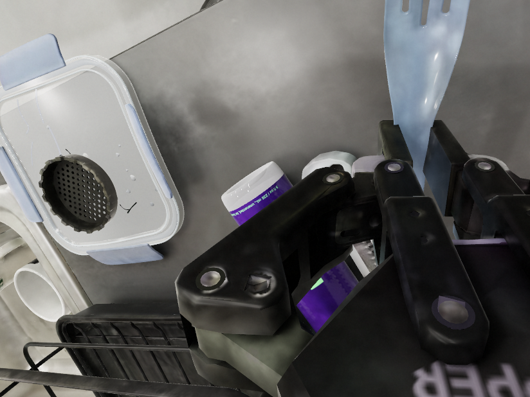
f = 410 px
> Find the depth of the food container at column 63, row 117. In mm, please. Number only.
349
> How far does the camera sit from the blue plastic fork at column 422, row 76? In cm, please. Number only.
15.1
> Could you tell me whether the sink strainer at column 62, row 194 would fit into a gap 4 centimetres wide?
no
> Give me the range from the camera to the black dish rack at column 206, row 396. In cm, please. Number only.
23.6
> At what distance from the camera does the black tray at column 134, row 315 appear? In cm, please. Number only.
36.3
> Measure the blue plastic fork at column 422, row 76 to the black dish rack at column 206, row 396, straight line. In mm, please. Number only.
212
